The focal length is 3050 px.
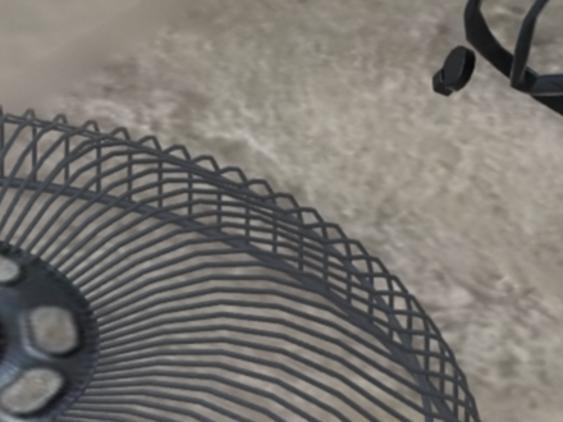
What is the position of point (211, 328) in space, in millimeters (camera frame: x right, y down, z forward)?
(-18, 29, 767)

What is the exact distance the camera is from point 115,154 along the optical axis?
834 millimetres

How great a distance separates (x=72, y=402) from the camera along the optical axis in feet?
2.459

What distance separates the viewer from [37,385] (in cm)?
75.4

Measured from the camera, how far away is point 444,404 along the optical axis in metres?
0.846

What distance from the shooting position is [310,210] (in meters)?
0.863

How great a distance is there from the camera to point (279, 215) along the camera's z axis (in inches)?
33.82

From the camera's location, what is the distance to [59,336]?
77.1 centimetres

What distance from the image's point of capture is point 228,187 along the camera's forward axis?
0.845 m

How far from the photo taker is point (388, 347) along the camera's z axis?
34.18 inches
